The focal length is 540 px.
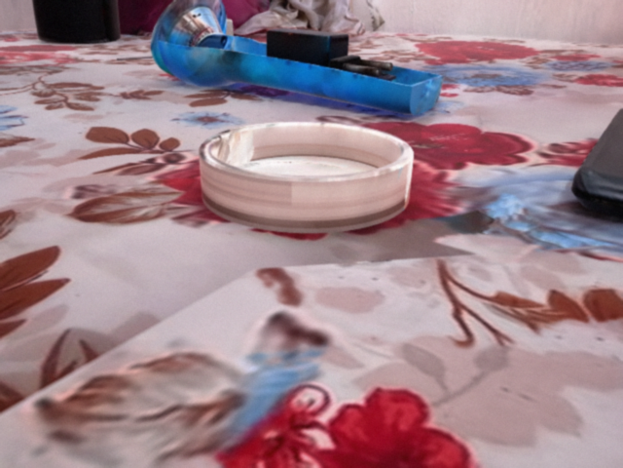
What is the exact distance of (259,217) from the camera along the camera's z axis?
135mm

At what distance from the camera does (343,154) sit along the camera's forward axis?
0.18m

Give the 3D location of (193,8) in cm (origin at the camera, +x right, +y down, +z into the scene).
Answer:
(-6.8, -13.0, 31.0)

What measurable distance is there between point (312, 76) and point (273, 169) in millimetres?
114

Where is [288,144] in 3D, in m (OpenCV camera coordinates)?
(-0.008, -0.031, 0.184)

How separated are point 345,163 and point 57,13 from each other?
1.457 feet

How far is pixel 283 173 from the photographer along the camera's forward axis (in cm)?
16.9

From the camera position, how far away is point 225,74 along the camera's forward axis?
0.30 meters

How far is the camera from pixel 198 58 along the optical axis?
11.88 inches

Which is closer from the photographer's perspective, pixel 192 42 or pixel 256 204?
pixel 256 204

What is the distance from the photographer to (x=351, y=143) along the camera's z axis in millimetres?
180

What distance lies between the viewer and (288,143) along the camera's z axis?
7.25 inches

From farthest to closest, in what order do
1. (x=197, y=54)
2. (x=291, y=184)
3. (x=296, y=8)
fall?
1. (x=296, y=8)
2. (x=197, y=54)
3. (x=291, y=184)

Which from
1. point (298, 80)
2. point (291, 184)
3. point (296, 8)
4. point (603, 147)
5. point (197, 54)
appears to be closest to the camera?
point (291, 184)

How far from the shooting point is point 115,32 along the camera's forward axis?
0.54 m

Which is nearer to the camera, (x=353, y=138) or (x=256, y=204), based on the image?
(x=256, y=204)

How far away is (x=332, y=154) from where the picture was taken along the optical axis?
0.607 feet

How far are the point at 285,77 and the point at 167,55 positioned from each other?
7.7 cm

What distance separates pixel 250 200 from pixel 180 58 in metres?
0.20

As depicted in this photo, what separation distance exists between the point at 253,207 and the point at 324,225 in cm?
1.8

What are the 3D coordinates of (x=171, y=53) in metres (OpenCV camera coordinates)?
(-0.079, -0.103, 0.305)

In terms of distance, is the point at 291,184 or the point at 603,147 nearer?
the point at 291,184

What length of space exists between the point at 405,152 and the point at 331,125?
38 millimetres
